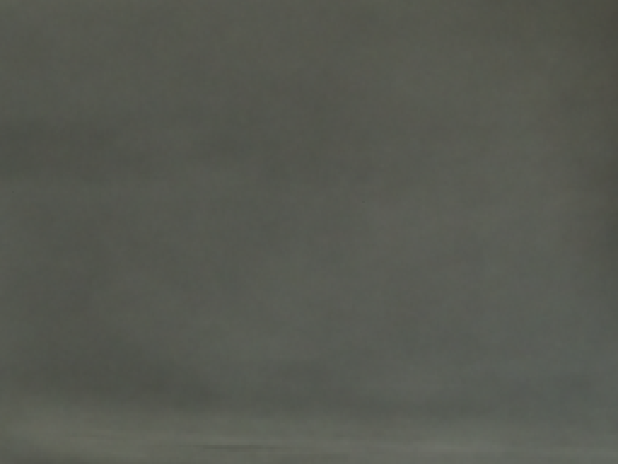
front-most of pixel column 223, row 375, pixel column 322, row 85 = pixel column 322, row 85
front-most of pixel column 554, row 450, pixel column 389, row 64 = pixel column 389, row 64
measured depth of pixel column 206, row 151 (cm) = 10.0
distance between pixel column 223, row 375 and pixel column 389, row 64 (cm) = 3.4
